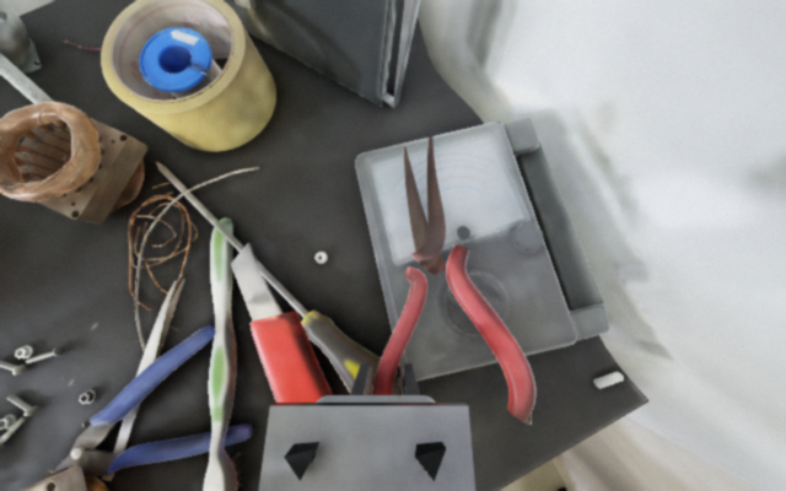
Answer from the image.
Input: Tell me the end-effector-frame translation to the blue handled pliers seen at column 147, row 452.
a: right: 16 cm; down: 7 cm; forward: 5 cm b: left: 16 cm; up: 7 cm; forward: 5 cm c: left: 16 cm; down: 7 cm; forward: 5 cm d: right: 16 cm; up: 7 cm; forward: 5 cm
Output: c
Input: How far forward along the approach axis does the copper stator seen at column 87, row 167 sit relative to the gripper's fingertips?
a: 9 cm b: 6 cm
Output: b
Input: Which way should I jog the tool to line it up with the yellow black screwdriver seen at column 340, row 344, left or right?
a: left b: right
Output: a
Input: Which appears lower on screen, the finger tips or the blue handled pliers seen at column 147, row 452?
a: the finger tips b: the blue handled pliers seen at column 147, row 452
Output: b
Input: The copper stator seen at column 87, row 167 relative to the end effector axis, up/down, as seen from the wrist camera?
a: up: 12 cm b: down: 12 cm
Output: a
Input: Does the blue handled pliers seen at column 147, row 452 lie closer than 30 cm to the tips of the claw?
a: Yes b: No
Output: a
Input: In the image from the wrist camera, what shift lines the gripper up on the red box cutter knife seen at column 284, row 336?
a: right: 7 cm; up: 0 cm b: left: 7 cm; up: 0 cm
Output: b
